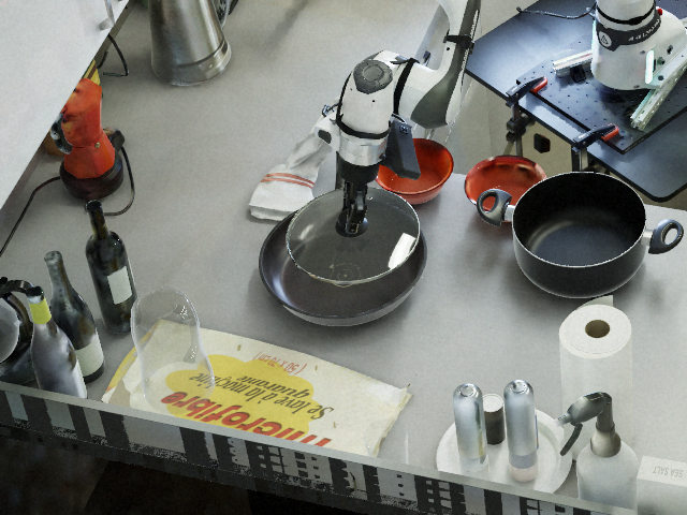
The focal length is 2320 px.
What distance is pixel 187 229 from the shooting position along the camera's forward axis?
4.463 metres

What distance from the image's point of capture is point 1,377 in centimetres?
419.4

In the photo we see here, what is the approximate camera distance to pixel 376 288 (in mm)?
4289

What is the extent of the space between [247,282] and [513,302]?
0.503 metres

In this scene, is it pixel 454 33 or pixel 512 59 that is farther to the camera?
pixel 512 59

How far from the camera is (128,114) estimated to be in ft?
15.464

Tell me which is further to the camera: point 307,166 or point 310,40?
point 310,40

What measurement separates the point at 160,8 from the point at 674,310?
4.008 ft

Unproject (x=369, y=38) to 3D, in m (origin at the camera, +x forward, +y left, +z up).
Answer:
(4.800, -0.054, 0.454)

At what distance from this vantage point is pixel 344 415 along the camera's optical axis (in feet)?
13.400

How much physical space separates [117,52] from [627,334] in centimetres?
147.1

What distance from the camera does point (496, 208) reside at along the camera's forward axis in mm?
4261

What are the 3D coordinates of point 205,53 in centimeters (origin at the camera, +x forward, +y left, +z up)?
(471.8, 28.0, 41.6)

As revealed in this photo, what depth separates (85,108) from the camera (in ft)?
14.450

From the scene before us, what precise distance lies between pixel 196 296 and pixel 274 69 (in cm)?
64.2

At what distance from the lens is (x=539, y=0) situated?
486.5cm

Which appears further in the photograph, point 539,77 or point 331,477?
point 539,77
